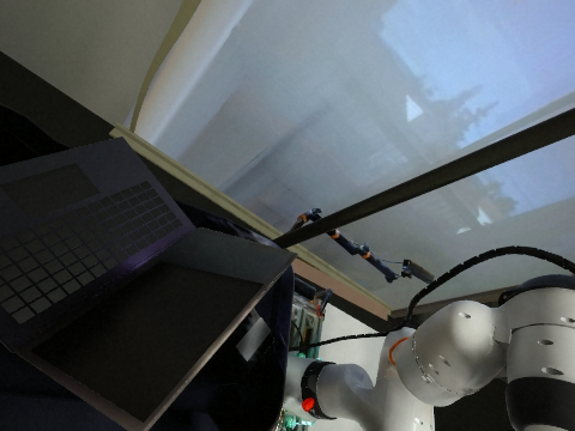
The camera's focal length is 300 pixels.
Prompt: Quick one: how much further out is the spot at pixel 285,286 than the spot at pixel 139,319? Roughly is fine. Tell me briefly.
Response: By about 28 cm.

Prompt: Determine the distance from the spot at pixel 485,320 to the laptop @ 11,234. Roughly is fine. Tell me briefly.
Response: roughly 64 cm

Prompt: Is the gap between the camera and the laptop @ 11,234 smaller than 32 cm?
Response: No

Prompt: camera to the spot at pixel 397,351 distance pls
Roughly is fine. Tell me briefly.
Response: The spot at pixel 397,351 sits about 52 cm away.

